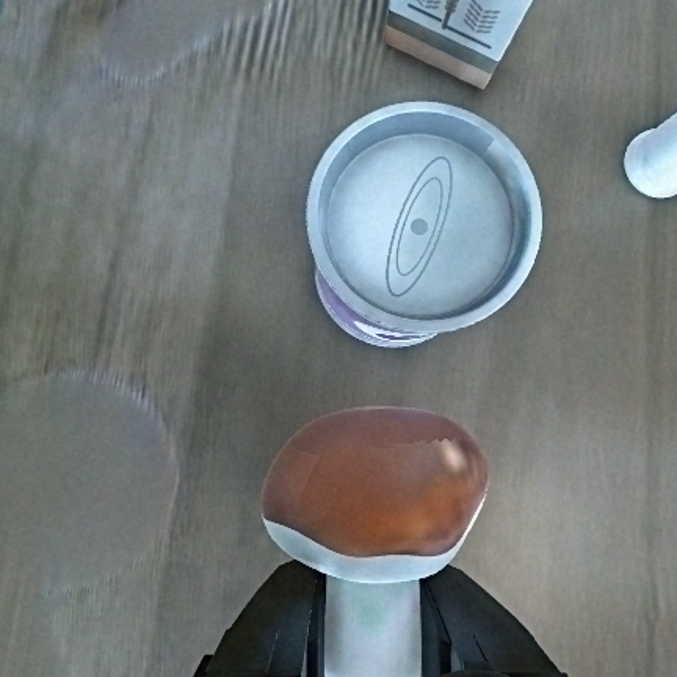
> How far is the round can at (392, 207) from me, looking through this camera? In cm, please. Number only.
12.3
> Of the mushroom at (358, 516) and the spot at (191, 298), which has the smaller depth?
mushroom at (358, 516)
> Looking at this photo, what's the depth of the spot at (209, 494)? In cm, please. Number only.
17.0
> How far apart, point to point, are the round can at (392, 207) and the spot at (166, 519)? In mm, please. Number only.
142
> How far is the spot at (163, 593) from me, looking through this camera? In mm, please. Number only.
166
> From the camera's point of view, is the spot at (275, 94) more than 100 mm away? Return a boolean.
true
